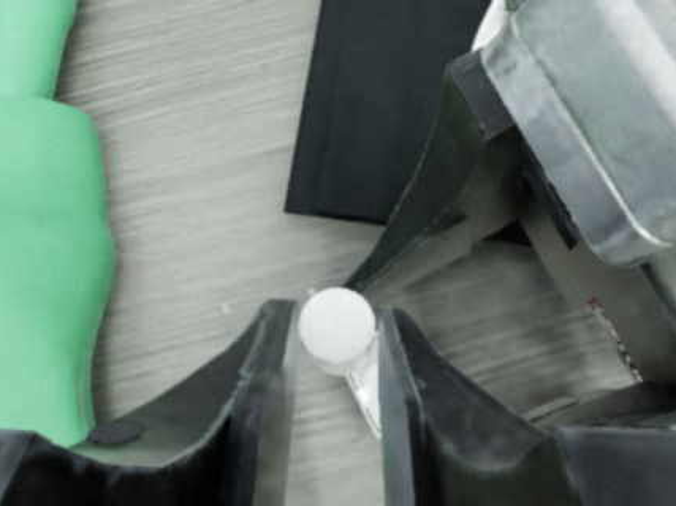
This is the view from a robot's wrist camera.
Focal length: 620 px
What's the camera's distance to the white nail polish cap near <347, 332>?
A: 1.5 inches
B: 9.1 inches
C: 2.7 inches
D: 5.0 inches
D

how much further back is the point at <35, 33> compared to the point at <358, 315>
A: 2.8 inches
B: 1.6 inches
C: 4.8 inches
D: 8.3 inches
C

What's the depth of the point at <388, 266> in this frame?
A: 7.9 inches
B: 5.4 inches
A

How much distance separates the camera from the point at <461, 392>?
A: 3.6 inches
B: 10.8 inches
C: 6.2 inches
D: 18.7 inches
A

Find how much deeper the point at <375, 505> is than the point at <281, 370> in this image.
A: 10.5 inches
B: 4.8 inches
B

